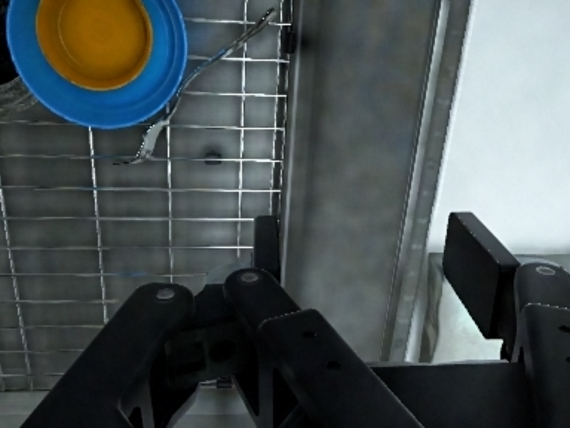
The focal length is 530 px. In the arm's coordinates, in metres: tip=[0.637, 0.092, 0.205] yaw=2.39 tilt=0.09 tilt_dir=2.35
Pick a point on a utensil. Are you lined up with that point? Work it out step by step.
Utensil: at (150, 137)
Going straight down, the gripper lands at: (268, 85)
Gap right in the picture ≈ -0.097 m
Gap up in the picture ≈ -0.033 m
Picture right, in the arm's axes = (cos(yaw), sin(yaw)) = (cos(2.39), sin(2.39)) = (-0.731, 0.683)
Picture up, in the arm's axes = (-sin(yaw), cos(yaw)) = (-0.683, -0.731)
Move = gap right * picture right + gap up * picture up = -0.097 * (-0.731, 0.683) + (-0.033) * (-0.683, -0.731) = (0.093, -0.042) m
Target = tip + move = (0.637, 0.092) + (0.093, -0.042) = (0.730, 0.050) m
Length of the move = sqrt(0.093^2 + (-0.042)^2) = 0.102 m
Lined up (within 0.02 m)? 0.102 >= 0.02, so no
